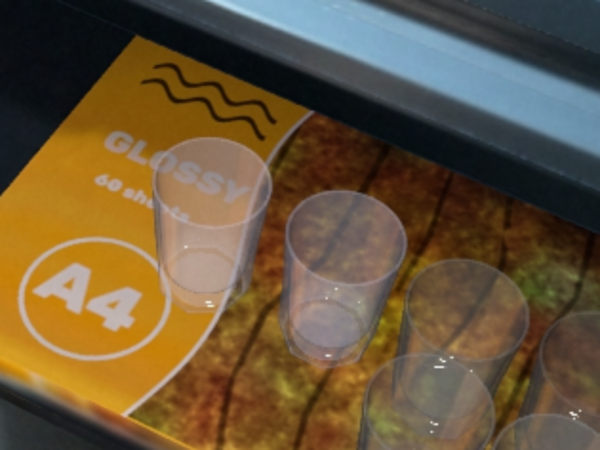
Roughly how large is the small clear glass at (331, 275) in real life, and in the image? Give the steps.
True size ≈ 7.9 cm
Edges: (300, 358), (362, 194)
Size in pixels = sqrt((362 - 300)^2 + (358 - 194)^2) = 175 px
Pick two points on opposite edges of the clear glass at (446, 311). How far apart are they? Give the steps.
True size ≈ 5.0 cm
Edges: (405, 293), (521, 345)
Size in pixels = sqrt((521 - 405)^2 + (345 - 293)^2) = 127 px
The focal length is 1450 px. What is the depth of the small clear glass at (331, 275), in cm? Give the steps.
Depth = focal length * true size / size in pixels = 1450 * 7.9 / 175 = 65.5 cm
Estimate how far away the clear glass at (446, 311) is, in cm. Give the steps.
Depth = focal length * true size / size in pixels = 1450 * 5.0 / 127 = 57.1 cm
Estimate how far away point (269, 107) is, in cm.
74.3
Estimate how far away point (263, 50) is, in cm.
39.4
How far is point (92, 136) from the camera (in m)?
0.718
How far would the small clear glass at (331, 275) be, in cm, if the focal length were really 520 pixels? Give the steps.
Depth = focal length * true size / size in pixels = 520 * 7.9 / 175 = 23.5 cm
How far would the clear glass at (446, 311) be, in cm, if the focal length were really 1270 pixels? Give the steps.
Depth = focal length * true size / size in pixels = 1270 * 5.0 / 127 = 50.0 cm
